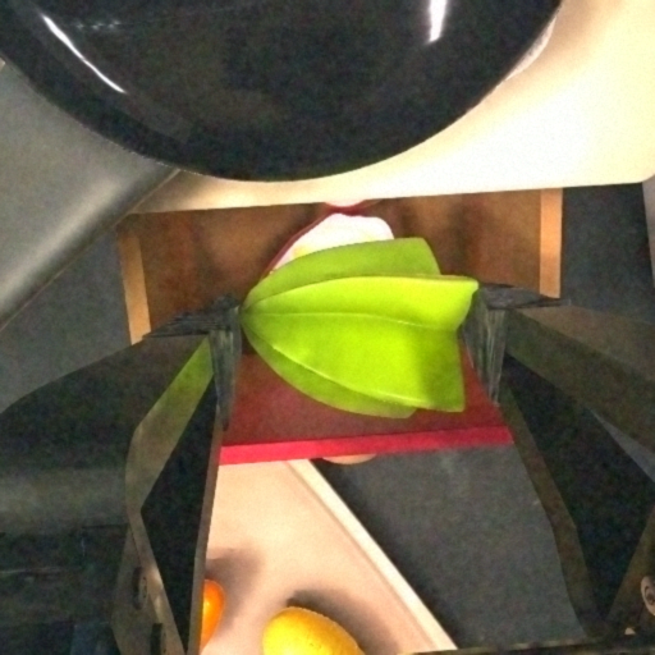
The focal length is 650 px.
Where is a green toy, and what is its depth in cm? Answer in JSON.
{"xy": [353, 338], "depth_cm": 13.8}
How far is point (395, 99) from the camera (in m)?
0.105
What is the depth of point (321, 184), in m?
0.147
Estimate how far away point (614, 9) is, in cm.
14.1
